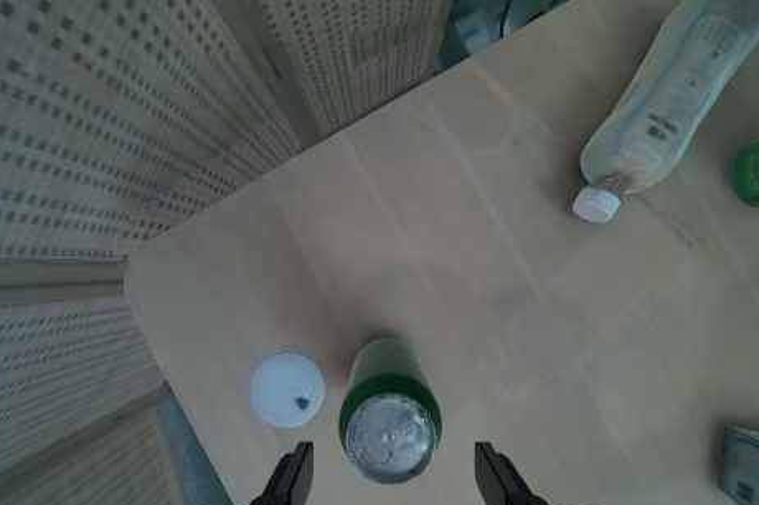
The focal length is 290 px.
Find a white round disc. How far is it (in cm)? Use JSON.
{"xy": [297, 395], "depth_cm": 27.7}
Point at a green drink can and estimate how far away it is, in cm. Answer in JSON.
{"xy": [403, 421], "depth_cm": 16.9}
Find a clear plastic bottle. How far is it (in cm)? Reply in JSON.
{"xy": [677, 60], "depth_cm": 22.8}
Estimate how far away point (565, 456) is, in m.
0.279
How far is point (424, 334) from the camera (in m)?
0.280
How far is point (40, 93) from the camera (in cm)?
28.7
